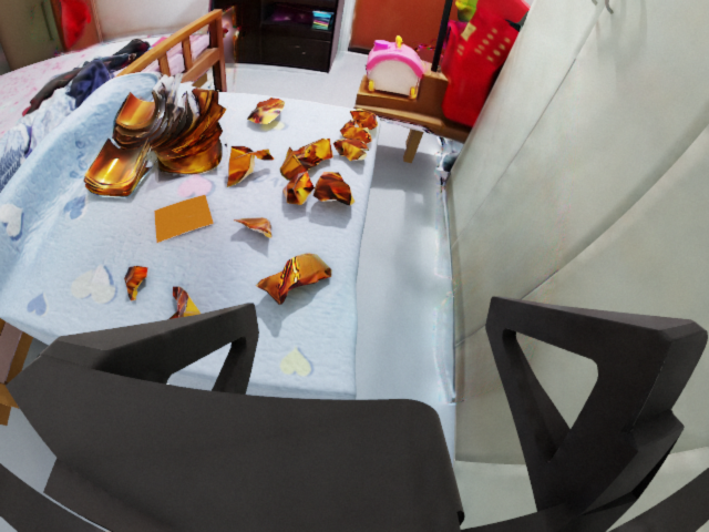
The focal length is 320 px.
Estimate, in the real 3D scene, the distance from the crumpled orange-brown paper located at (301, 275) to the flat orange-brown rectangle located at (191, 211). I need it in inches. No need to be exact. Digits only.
10
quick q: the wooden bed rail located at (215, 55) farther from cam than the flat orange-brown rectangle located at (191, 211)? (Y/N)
Y
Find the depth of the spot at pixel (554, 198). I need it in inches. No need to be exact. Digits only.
24
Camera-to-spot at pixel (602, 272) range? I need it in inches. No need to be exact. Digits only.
18
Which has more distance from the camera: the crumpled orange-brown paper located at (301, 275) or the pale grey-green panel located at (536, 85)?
pale grey-green panel
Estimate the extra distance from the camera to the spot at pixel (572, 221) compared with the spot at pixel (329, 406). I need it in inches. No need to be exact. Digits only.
20
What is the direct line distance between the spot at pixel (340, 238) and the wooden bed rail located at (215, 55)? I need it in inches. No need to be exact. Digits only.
43
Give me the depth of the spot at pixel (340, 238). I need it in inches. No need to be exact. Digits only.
21
